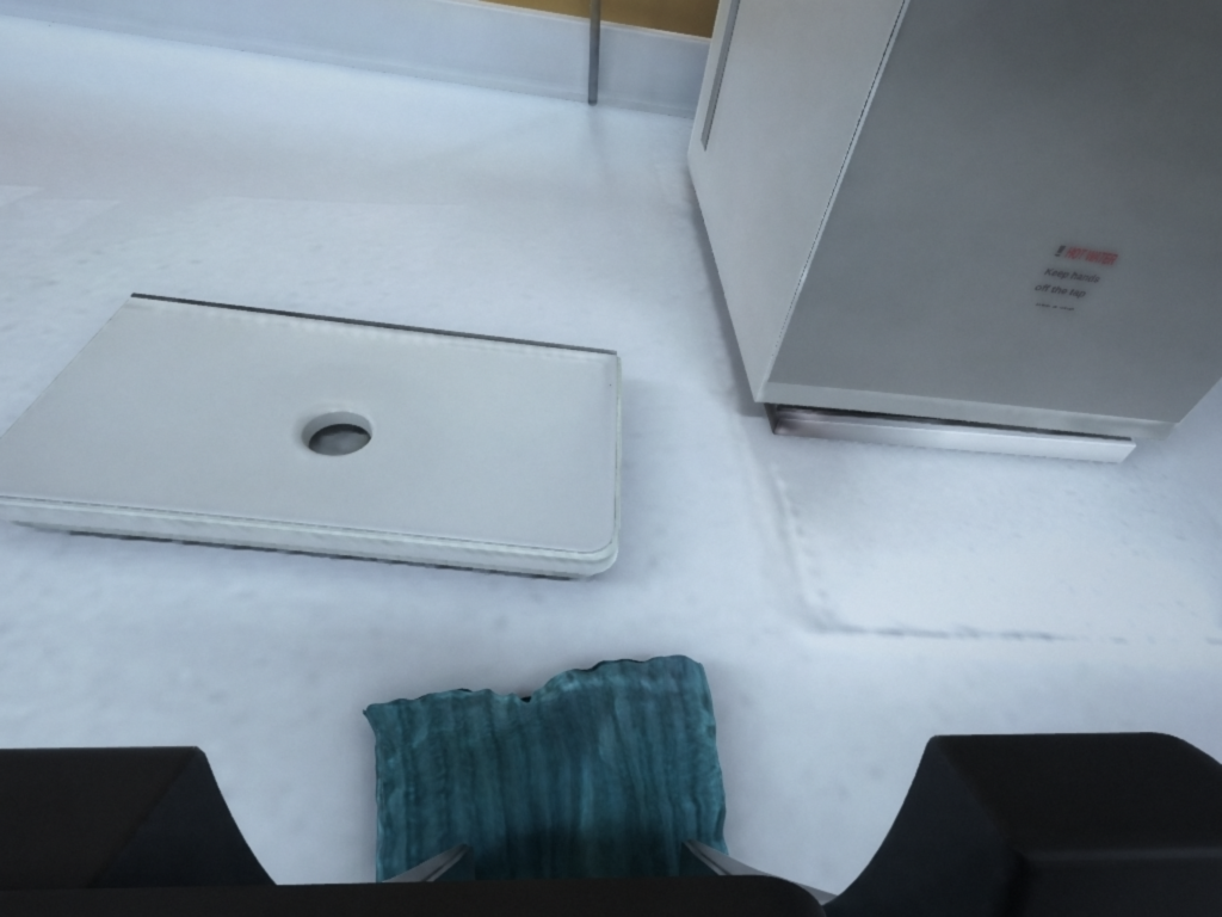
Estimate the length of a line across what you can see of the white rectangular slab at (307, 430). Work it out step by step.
Physical size ≈ 17.9 cm
Endpoints: (29, 405), (620, 460)
Size in the image = sqrt((620 - 29)^2 + (460 - 405)^2) = 594 px
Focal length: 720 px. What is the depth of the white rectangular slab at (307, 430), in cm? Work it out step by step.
Depth = focal length * physical size / size in the image = 720 * 17.9 / 594 = 21.7 cm
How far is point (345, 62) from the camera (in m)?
0.520
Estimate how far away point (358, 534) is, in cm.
19.9
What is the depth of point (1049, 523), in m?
0.281
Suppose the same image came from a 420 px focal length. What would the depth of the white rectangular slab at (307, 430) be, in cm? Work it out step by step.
Depth = focal length * physical size / size in the image = 420 * 17.9 / 594 = 12.7 cm
